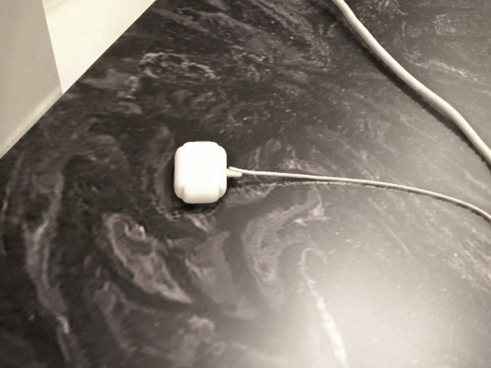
gripper opening for the white charger @ <204, 163>:
55 millimeters.
3D distance between the thick white power cable @ <487, 154> and the white charger @ <204, 163>:
254 millimeters.
the white charger @ <204, 163> z distance from camera:
645 millimeters.
the thick white power cable @ <487, 154> distance from lens:
698 millimeters.
